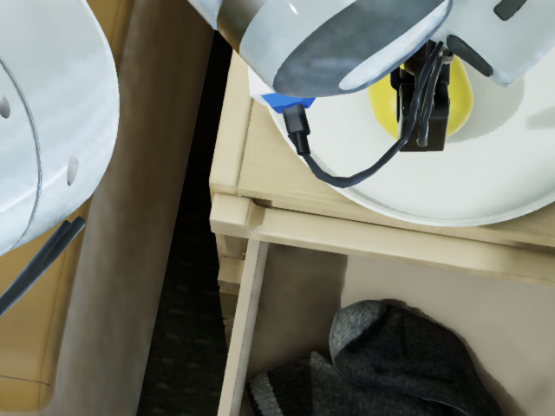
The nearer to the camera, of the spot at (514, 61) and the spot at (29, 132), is the spot at (29, 132).
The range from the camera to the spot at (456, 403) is 1.558 m.
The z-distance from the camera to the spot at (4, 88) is 0.861 m.
